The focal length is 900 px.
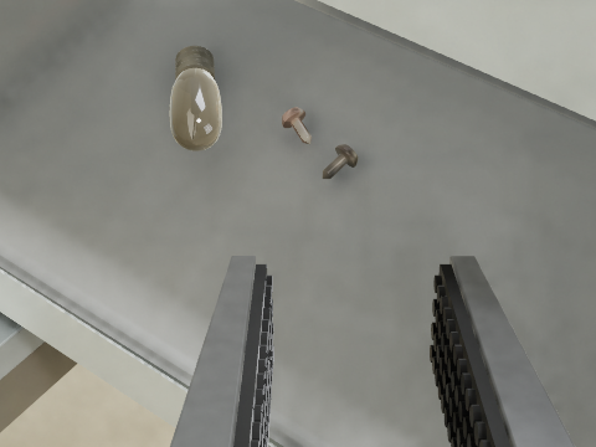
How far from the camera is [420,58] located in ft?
1.101

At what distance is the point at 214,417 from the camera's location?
11.7 centimetres

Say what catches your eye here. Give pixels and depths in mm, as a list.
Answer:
- small screw (342, 160): 296 mm
- lamp bulb (196, 68): 310 mm

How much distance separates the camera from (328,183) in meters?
0.299

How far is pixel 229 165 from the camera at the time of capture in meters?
0.304

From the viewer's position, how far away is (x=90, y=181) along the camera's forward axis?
0.301 meters

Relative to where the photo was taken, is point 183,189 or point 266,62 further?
point 266,62

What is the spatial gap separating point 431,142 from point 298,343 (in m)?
0.091

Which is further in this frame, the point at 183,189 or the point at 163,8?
the point at 163,8

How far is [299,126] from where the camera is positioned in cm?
30.7

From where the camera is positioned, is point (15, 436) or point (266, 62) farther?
point (15, 436)

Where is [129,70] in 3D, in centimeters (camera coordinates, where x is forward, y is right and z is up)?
(33.4, -6.2, 5.7)

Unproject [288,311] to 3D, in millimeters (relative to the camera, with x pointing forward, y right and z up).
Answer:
(268, -3, -26)

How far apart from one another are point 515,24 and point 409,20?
1.4cm

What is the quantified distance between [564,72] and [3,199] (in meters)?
0.234

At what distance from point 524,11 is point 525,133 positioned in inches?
8.65

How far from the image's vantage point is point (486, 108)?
0.319 meters

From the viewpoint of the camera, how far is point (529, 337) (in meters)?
0.261
